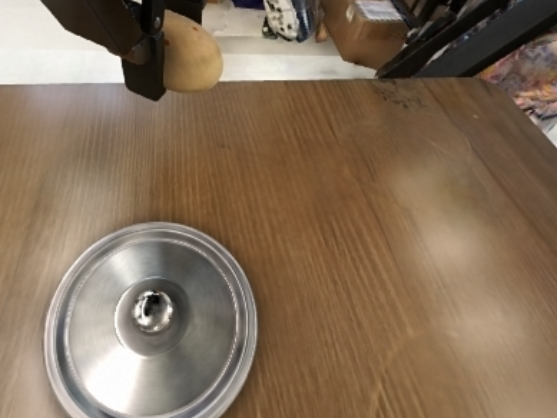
Query: i need the depth for the silver pot lid @ [172, 319]
Options: 15.9 cm | 48.7 cm | 27.8 cm
Result: 15.9 cm
Query: farther from camera: the potato @ [192, 65] or pixel [526, 291]?
Options: the potato @ [192, 65] | pixel [526, 291]
Result: pixel [526, 291]
Query: What's the straight distance from the silver pot lid @ [172, 319] over to the potato @ [192, 65]?
Options: 11.9 cm | 6.5 cm
Result: 11.9 cm
Query: Work out how far pixel [304, 322] is from the camera's viewpoint.
Options: 35.3 cm | 18.1 cm | 9.3 cm | 69.0 cm
Result: 18.1 cm
